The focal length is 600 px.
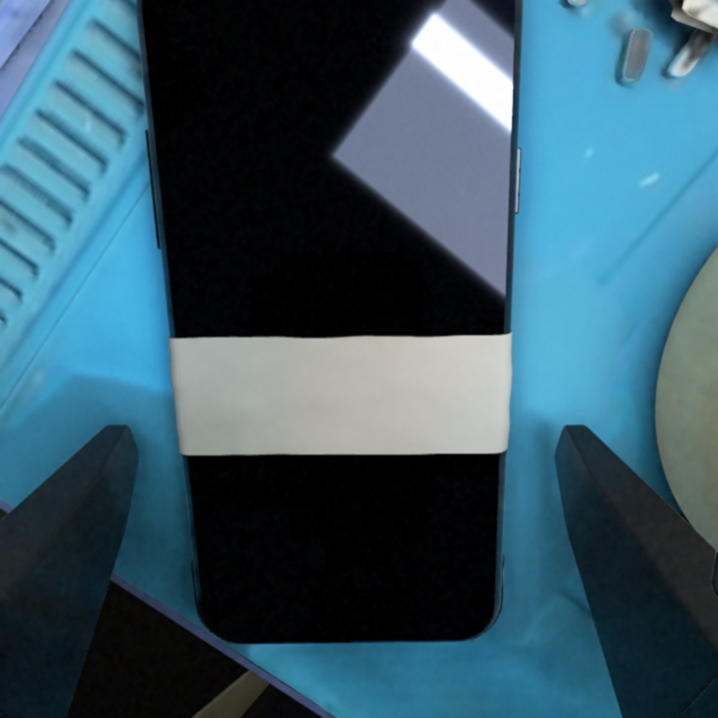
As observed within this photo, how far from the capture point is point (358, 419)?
12.1 centimetres

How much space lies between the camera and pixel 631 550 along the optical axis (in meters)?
0.093

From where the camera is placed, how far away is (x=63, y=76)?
0.113 metres

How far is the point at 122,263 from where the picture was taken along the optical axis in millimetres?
122

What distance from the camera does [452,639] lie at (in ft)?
0.438

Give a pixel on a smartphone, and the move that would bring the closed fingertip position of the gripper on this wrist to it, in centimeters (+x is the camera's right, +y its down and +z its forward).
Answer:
(375, 467), offset (0.6, 0.6, 0.2)

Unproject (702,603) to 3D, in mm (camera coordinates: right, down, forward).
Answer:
(47, 33, 81)

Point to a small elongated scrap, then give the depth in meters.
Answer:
[689, 53], 0.109 meters

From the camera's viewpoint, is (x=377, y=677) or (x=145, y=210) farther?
(x=377, y=677)

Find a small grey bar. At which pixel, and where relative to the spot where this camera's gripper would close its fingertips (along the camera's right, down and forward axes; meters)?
[635,57], offset (0.053, -0.072, -0.013)

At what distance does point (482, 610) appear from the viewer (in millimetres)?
132

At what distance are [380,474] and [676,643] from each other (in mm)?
59

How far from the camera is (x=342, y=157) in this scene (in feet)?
0.357

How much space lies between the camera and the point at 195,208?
11.2cm

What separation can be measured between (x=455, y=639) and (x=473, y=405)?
0.055m

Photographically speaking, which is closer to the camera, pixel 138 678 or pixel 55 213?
pixel 55 213

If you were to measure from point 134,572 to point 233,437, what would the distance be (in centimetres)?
4.7

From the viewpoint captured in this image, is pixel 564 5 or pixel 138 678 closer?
pixel 564 5

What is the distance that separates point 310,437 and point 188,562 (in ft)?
0.153

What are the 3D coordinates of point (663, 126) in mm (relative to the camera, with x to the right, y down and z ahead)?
(58, -45, 114)
